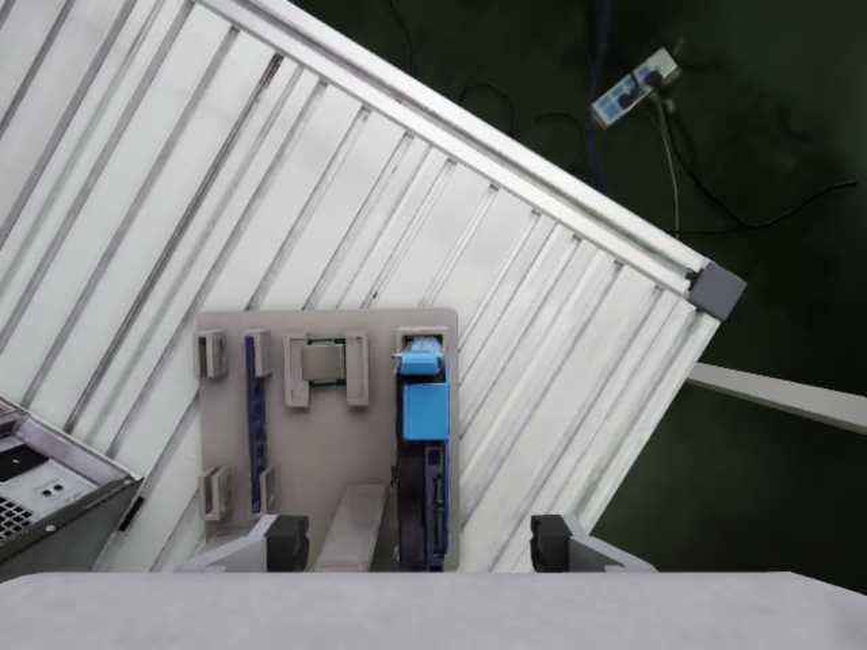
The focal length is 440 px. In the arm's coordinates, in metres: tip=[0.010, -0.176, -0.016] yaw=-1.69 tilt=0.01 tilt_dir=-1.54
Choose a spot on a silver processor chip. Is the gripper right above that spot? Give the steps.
Silver processor chip: at (327, 362)
Going straight down, the gripper lands at: (422, 473)
Offset right in the image ~ -0.076 m
Offset up in the image ~ 0.035 m
Image right, in the arm's axes = (cos(yaw), sin(yaw)) = (cos(-1.69), sin(-1.69)) = (-0.119, -0.993)
Image up, in the arm's axes = (-sin(yaw), cos(yaw)) = (0.993, -0.119)
Move = offset right * image right + offset up * image up = -0.076 * (-0.119, -0.993) + 0.035 * (0.993, -0.119) = (0.044, 0.071) m
Target = tip + move = (0.010, -0.176) + (0.044, 0.071) = (0.054, -0.105) m
Length of the move = sqrt(0.044**2 + 0.071**2) = 0.084 m
Lined up (within 0.02 m)? 0.084 >= 0.02, so no
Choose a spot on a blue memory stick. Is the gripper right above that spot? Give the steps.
Blue memory stick: at (254, 432)
Going straight down, the gripper lands at: (422, 473)
Offset right in the image ~ -0.129 m
Offset up in the image ~ -0.016 m (measured in the arm's xy plane; from this camera angle, the point appears above the landing spot)
Image right, in the arm's axes = (cos(yaw), sin(yaw)) = (cos(-1.69), sin(-1.69)) = (-0.119, -0.993)
Image up, in the arm's axes = (-sin(yaw), cos(yaw)) = (0.993, -0.119)
Move = offset right * image right + offset up * image up = -0.129 * (-0.119, -0.993) + (-0.016) * (0.993, -0.119) = (-0.001, 0.130) m
Target = tip + move = (0.010, -0.176) + (-0.001, 0.130) = (0.009, -0.046) m
Length of the move = sqrt((-0.001)**2 + 0.130**2) = 0.130 m
Lined up (within 0.02 m)? 0.130 >= 0.02, so no
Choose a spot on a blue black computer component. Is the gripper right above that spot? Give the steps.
Blue black computer component: at (428, 404)
Going straight down, the gripper lands at: (422, 473)
Offset right in the image ~ 0.003 m
Offset up in the image ~ 0.034 m
Image right, in the arm's axes = (cos(yaw), sin(yaw)) = (cos(-1.69), sin(-1.69)) = (-0.119, -0.993)
Image up, in the arm's axes = (-sin(yaw), cos(yaw)) = (0.993, -0.119)
Move = offset right * image right + offset up * image up = 0.003 * (-0.119, -0.993) + 0.034 * (0.993, -0.119) = (0.033, -0.007) m
Target = tip + move = (0.010, -0.176) + (0.033, -0.007) = (0.043, -0.183) m
Length of the move = sqrt(0.033**2 + (-0.007)**2) = 0.034 m
Lined up (within 0.02 m)? 0.034 >= 0.02, so no
